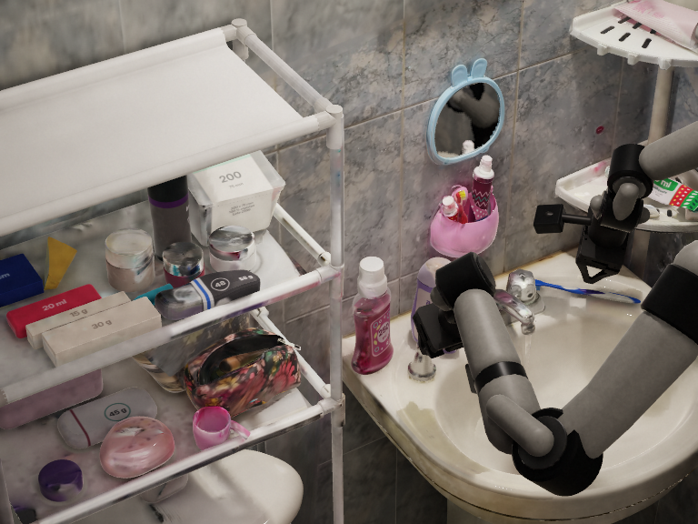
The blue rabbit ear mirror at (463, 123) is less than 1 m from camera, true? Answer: no
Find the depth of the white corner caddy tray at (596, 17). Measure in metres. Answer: 2.17 m
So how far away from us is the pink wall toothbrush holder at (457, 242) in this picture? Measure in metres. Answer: 2.24 m
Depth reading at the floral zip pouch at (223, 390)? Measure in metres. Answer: 1.90 m
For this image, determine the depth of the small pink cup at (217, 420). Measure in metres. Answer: 1.92 m
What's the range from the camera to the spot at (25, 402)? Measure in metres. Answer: 1.91 m
